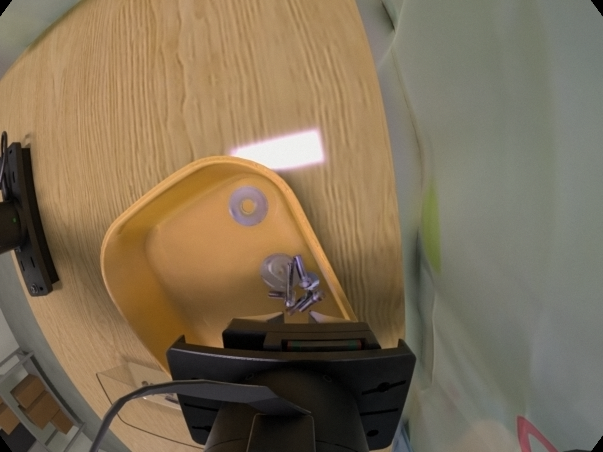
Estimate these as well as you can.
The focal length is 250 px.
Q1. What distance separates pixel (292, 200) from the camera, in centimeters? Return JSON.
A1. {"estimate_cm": 13.5}

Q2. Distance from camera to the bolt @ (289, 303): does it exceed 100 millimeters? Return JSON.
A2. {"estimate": true}

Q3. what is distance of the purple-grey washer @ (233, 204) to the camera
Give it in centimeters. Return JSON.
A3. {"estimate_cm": 19.3}

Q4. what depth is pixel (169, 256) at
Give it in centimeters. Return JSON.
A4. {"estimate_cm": 20.5}

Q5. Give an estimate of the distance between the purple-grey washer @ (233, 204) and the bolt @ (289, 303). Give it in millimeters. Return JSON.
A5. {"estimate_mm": 90}

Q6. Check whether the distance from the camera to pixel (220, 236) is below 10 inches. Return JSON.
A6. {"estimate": true}

